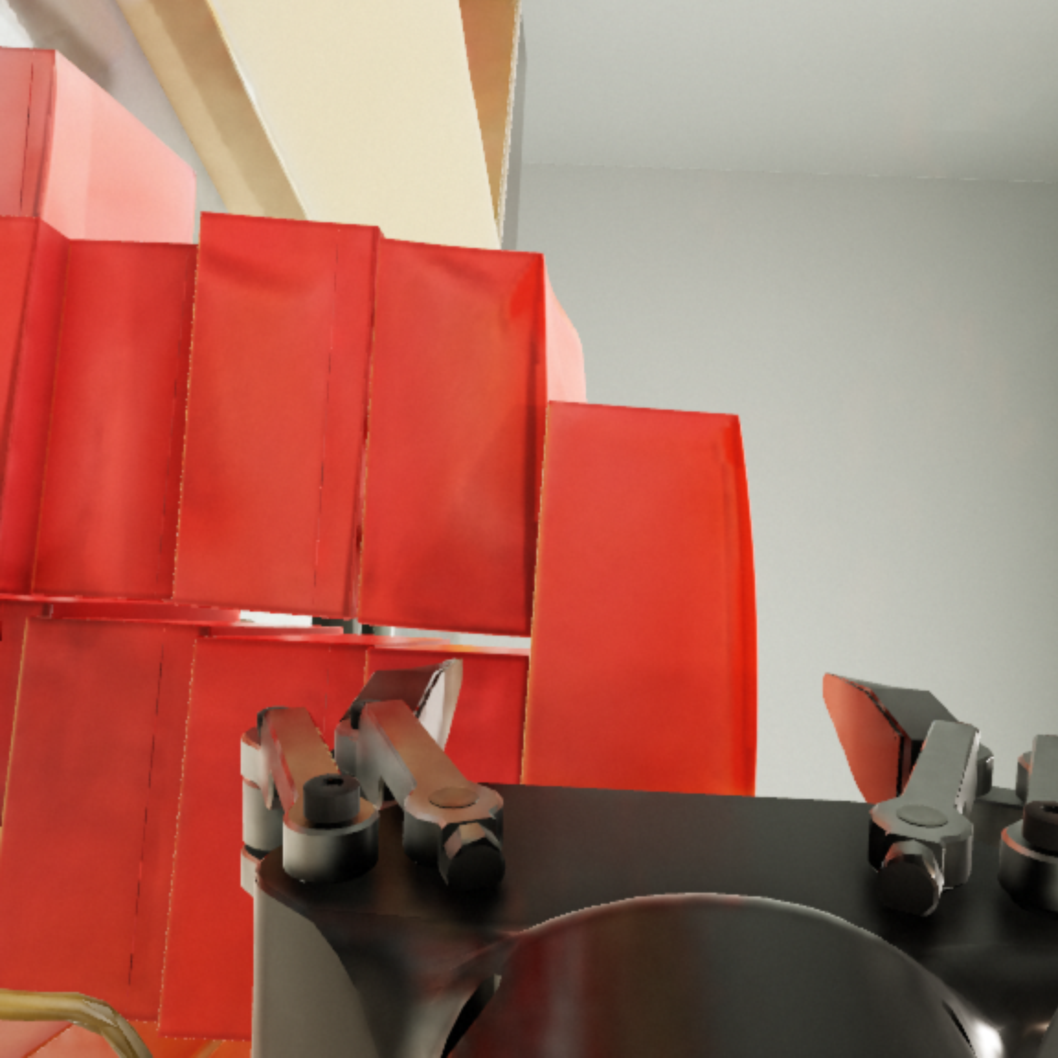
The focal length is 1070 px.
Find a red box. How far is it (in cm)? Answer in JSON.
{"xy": [680, 719], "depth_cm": 22.1}
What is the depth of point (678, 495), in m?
0.248
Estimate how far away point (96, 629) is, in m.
0.277
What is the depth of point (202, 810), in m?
0.269
